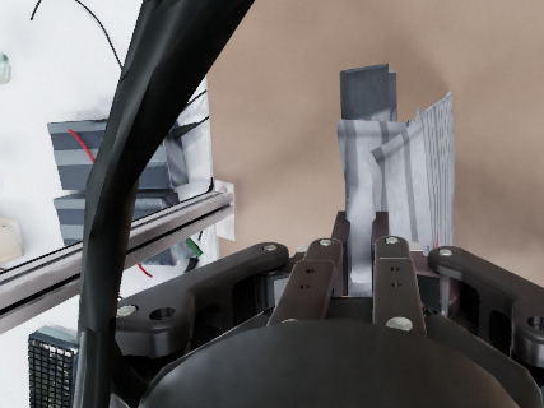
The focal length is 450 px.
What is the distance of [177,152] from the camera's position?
32.46 inches

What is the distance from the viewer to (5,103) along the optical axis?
100.9cm

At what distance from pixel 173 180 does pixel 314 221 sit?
0.814 feet

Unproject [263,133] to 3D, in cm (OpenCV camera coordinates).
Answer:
(-0.6, -11.7, 75.0)

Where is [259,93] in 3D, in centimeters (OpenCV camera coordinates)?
(-1.2, -17.8, 73.5)

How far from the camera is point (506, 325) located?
0.126 m

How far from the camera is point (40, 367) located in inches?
43.12

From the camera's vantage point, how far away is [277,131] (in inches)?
29.03

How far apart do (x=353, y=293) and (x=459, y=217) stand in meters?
0.483

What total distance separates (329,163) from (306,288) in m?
0.601

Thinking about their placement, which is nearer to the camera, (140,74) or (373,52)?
(140,74)

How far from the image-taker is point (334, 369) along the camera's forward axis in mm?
57

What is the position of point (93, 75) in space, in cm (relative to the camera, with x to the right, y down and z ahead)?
(-30.1, -23.2, 88.9)

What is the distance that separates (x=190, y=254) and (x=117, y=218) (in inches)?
32.83

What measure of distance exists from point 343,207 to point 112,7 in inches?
20.54

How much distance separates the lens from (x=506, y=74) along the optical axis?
1.786 feet

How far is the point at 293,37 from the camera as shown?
68.2cm

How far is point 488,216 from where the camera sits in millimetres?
604

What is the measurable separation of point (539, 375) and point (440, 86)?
0.568m

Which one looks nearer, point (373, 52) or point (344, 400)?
point (344, 400)
